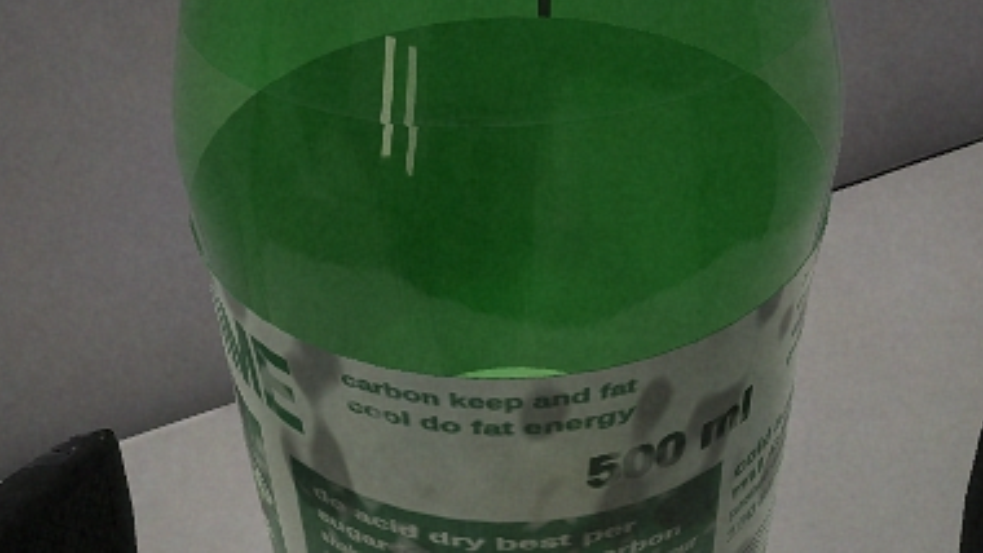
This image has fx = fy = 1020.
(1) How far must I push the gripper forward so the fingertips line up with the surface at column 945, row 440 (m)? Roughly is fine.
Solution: The surface at column 945, row 440 is 0.13 metres ahead.
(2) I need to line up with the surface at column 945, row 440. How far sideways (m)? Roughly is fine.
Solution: Around 0.11 metres to the right.
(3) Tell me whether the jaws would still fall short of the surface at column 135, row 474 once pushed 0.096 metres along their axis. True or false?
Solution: True
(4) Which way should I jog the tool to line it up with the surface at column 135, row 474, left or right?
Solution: Easy: left.
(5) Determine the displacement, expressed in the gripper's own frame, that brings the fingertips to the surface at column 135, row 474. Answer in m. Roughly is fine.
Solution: It's 0.10 metres to the left, 0.09 metres down and 0.13 metres forward.
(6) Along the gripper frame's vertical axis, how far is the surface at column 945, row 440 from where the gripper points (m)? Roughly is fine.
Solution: It's 0.08 metres down.
